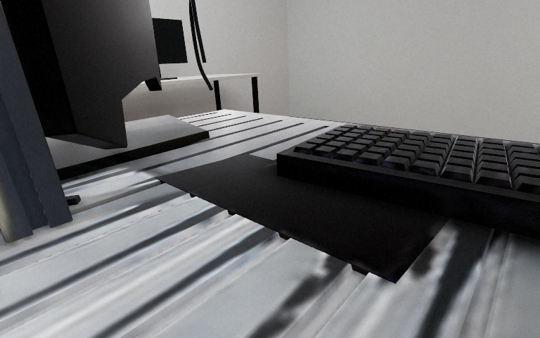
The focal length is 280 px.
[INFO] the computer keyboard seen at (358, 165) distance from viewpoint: 7.1 in.
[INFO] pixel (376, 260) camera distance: 4.8 in.
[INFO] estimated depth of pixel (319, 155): 7.9 in.
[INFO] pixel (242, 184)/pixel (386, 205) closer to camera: Pixel (386, 205).
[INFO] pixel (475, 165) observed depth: 6.8 in.
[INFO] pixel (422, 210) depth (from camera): 6.2 in.
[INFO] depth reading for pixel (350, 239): 5.4 in.
